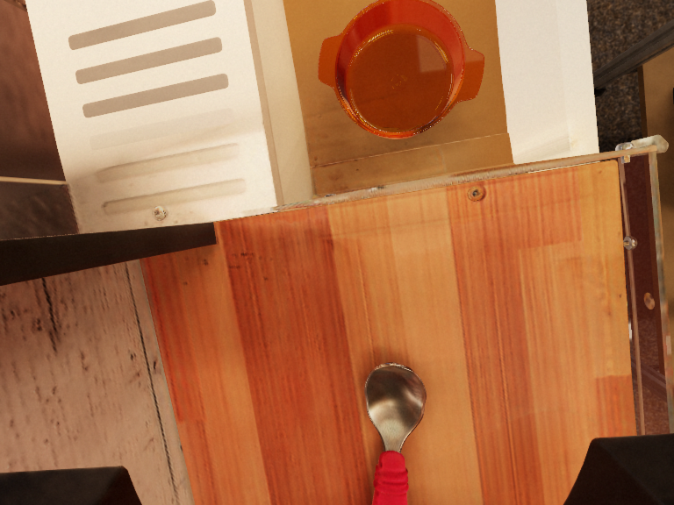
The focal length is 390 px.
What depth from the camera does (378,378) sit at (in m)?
0.203

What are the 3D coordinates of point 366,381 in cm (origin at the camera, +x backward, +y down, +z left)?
(-20.3, 6.7, -1.5)

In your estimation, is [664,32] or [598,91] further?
[598,91]

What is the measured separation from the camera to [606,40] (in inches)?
25.06

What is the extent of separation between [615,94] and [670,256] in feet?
0.983

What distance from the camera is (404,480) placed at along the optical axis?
0.663 feet

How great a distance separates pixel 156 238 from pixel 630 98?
77.1 cm

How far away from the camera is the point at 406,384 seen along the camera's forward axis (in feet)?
0.667

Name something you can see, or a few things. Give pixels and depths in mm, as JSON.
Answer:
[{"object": "clear orange bowl", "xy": [391, 80], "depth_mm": 286}, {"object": "spoon", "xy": [394, 399], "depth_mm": 207}]

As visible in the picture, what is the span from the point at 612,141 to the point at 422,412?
2.184ft

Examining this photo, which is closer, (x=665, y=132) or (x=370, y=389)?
(x=370, y=389)

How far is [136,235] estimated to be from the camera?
0.155 m

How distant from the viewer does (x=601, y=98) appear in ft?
2.125

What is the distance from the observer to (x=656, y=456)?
0.043 m

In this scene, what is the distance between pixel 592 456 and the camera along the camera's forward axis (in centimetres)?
4.7

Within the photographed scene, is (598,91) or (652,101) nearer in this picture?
(652,101)

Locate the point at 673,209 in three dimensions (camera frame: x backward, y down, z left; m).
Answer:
(-0.499, -0.055, -0.426)
